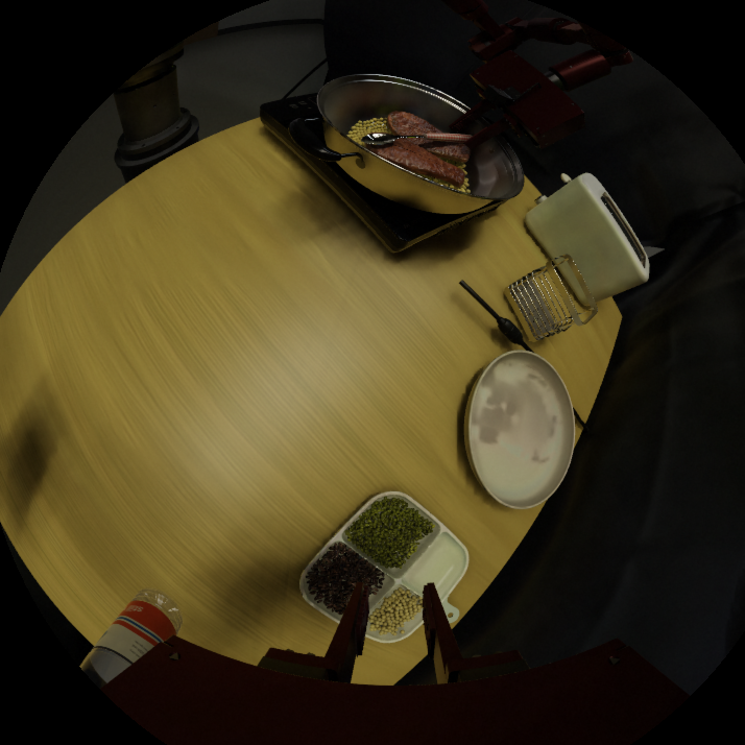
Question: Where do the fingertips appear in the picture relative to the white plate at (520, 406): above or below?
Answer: below

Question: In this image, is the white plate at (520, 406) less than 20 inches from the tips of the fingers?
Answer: yep

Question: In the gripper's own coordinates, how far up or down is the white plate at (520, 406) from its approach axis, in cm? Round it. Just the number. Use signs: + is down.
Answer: -13

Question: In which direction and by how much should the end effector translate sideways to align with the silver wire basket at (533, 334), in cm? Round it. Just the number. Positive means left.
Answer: -21

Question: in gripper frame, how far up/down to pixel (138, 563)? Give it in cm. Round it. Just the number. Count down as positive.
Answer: 6

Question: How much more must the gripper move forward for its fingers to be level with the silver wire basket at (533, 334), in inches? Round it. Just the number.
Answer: 9

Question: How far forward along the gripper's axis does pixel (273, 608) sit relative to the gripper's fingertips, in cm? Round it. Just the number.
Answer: 11

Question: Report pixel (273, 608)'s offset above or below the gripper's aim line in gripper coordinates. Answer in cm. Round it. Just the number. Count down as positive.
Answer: 10

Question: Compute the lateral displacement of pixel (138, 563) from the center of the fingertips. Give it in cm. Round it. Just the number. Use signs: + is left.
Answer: 28

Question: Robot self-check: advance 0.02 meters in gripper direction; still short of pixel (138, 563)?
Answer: yep

